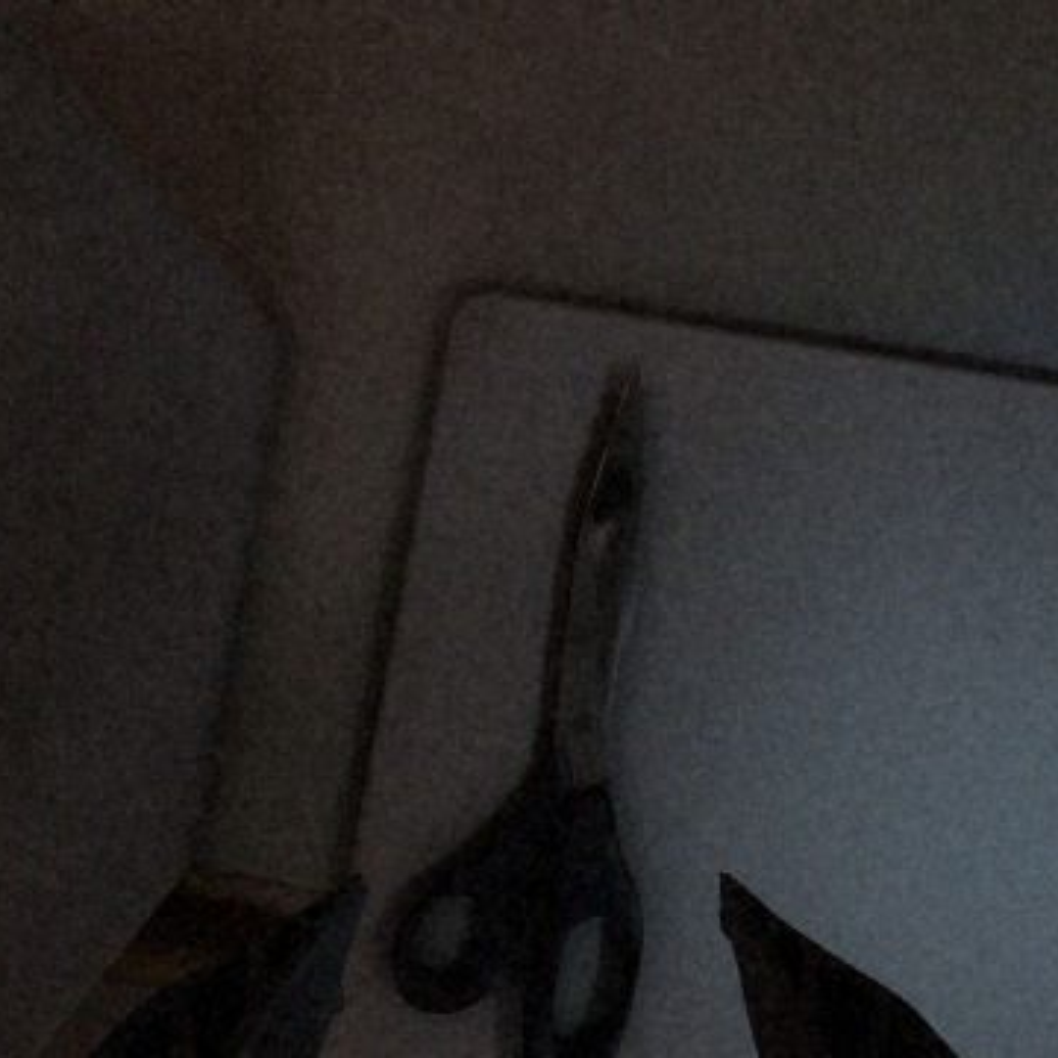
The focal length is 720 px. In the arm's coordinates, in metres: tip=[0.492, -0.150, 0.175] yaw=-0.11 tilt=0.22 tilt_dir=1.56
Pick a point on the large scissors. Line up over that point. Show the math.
Large scissors: pixel (595, 648)
Where the gripper would land: (564, 756)
Offset right in the picture ≈ 0.010 m
Offset up in the picture ≈ 0.036 m
Picture right, in the arm's axes = (cos(yaw), sin(yaw)) = (cos(-0.11), sin(-0.11)) = (0.994, -0.110)
Picture up, in the arm's axes = (-sin(yaw), cos(yaw)) = (0.110, 0.994)
Move = offset right * picture right + offset up * picture up = 0.010 * (0.994, -0.110) + 0.036 * (0.110, 0.994) = (0.014, 0.035) m
Goal = tip + move = (0.492, -0.150) + (0.014, 0.035) = (0.506, -0.115) m
Distance to move = sqrt(0.014^2 + 0.035^2) = 0.038 m
Lined up already (within 0.02 m)? 0.038 >= 0.02, so no
